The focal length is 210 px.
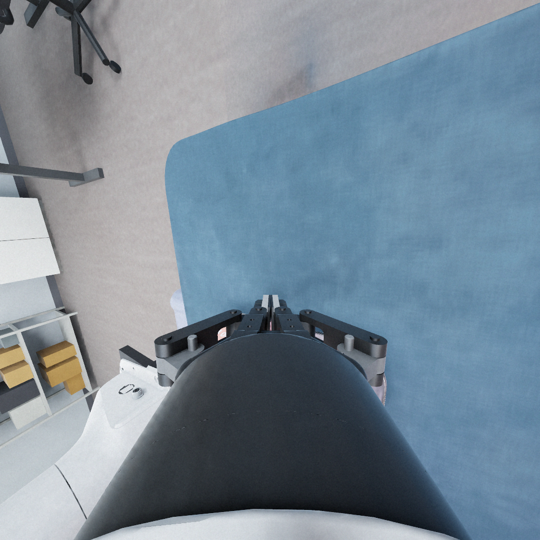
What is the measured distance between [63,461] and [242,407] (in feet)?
1.351

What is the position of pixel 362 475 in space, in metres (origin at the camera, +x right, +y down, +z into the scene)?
(0.013, 0.028, 0.028)

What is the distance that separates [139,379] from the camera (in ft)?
1.257

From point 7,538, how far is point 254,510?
0.398m

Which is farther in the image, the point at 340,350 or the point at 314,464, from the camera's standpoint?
the point at 340,350

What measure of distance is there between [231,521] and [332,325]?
0.117 meters

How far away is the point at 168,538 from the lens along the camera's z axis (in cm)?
1.7

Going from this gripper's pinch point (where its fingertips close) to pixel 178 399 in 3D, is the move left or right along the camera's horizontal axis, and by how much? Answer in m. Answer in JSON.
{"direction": "left", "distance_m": 0.021}

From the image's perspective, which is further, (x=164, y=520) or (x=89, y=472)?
(x=89, y=472)

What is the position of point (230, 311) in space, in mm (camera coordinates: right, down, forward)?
(-28, 30, 146)

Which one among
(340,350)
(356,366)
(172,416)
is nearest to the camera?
(172,416)

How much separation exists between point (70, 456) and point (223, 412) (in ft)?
1.332

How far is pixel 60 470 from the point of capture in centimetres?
25.4

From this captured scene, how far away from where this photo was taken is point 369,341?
0.353 ft

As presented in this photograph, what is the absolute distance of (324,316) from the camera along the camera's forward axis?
140 millimetres

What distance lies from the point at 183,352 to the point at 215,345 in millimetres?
20

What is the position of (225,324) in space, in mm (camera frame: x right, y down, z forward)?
(-29, 35, 135)

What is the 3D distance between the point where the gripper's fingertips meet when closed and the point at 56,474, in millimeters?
340

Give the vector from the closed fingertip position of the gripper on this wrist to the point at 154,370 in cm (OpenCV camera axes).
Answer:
(-20.4, 14.3, 17.2)

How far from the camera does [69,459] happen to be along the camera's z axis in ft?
0.872

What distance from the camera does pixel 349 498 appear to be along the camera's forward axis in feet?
0.082

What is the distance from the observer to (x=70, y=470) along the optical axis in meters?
0.253

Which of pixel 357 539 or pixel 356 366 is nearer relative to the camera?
pixel 357 539

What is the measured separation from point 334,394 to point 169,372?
0.302 feet

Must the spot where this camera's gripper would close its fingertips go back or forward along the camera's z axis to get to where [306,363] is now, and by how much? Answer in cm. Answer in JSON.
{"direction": "back", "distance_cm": 14.2}

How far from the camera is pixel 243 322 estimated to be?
11.9 cm

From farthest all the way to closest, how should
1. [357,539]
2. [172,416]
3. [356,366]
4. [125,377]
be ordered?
[125,377] > [356,366] > [172,416] > [357,539]
